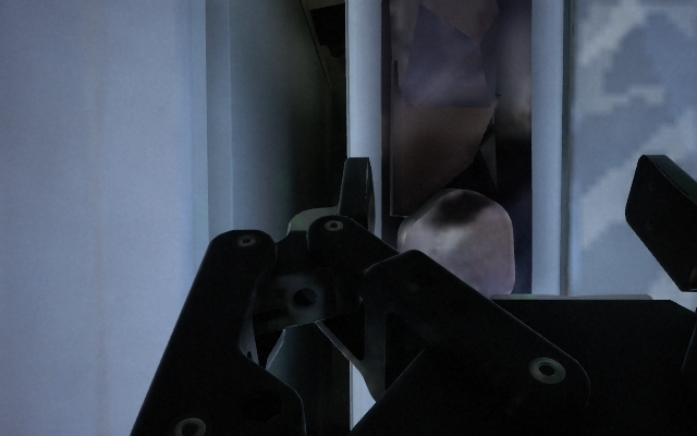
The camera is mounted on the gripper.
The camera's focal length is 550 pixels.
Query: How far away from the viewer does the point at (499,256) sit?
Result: Somewhere near 0.180 m.
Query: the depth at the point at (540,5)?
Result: Estimated at 0.218 m.
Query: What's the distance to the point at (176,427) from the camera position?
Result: 0.075 m from the camera.
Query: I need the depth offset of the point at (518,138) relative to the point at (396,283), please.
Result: Around 0.116 m deeper.
